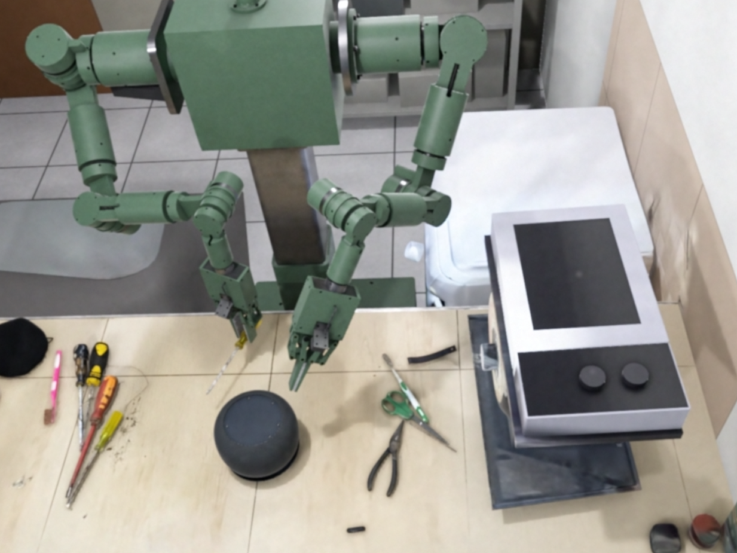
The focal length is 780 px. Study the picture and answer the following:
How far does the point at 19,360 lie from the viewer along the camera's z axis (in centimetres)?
173.8

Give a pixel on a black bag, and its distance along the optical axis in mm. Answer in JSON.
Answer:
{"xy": [16, 357], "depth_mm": 1741}

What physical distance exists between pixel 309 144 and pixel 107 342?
2.157 feet

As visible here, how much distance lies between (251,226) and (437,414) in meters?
1.863

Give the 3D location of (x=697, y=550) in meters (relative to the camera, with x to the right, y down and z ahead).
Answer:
(0.585, 0.486, 1.389)

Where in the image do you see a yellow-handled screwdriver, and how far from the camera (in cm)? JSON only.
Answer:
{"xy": [115, 415], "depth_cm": 164.3}

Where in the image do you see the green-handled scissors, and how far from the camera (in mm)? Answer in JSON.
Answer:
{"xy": [402, 406], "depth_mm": 1615}

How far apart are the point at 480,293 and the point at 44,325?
3.471 feet

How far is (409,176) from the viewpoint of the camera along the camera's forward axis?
1.574 m

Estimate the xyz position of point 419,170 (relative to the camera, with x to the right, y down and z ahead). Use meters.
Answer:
(0.101, -0.208, 1.536)

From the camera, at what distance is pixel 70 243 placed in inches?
129.47

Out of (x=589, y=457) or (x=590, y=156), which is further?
(x=590, y=156)

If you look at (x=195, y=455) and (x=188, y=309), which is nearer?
(x=195, y=455)

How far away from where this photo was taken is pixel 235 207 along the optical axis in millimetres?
3354

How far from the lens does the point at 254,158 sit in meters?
1.704

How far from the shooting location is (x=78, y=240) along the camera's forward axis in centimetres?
329.6

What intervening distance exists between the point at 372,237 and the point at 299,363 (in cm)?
181.3

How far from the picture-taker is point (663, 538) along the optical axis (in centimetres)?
138.9

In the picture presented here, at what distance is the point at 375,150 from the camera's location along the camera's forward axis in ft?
11.597

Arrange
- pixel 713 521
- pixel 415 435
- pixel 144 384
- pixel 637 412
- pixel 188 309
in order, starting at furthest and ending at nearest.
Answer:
pixel 188 309 → pixel 144 384 → pixel 415 435 → pixel 713 521 → pixel 637 412
